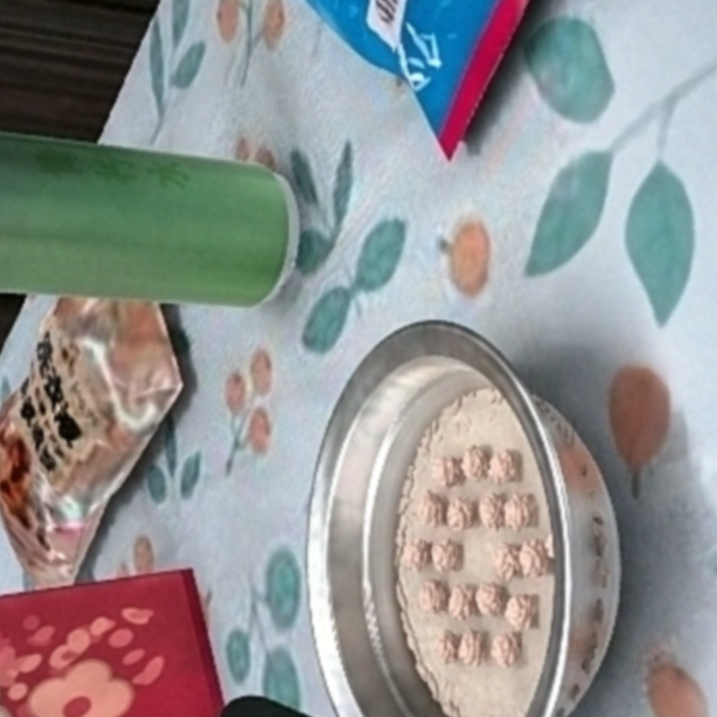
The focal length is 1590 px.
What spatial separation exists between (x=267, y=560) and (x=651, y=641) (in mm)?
224

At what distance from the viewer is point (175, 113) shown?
2.290ft

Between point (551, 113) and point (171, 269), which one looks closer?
point (551, 113)

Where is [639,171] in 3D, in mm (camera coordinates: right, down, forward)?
(76, -50, 425)

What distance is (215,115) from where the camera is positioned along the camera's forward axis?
663 mm

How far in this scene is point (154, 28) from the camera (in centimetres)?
71.8

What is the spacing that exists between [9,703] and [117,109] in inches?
11.39

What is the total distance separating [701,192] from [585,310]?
55 millimetres

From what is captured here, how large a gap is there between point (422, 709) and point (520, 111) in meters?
0.180

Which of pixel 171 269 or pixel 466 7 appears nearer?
pixel 466 7

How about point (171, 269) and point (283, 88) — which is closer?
point (171, 269)

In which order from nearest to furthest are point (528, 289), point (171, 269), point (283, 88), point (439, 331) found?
point (439, 331), point (528, 289), point (171, 269), point (283, 88)

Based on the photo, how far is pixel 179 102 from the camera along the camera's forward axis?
694 millimetres

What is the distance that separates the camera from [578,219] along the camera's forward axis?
447 millimetres

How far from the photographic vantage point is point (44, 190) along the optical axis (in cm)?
54.2

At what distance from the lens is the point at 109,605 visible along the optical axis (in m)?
0.644

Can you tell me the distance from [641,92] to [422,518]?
14.0 cm

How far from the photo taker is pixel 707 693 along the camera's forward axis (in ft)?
1.288

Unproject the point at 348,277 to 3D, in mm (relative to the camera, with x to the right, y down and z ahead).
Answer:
(-4, -29, 561)

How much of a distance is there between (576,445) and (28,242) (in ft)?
0.713

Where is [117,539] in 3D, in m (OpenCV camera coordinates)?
(-0.111, 0.084, 0.738)

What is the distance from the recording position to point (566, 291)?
0.451 metres

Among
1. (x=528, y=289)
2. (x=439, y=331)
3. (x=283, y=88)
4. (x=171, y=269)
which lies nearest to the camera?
(x=439, y=331)
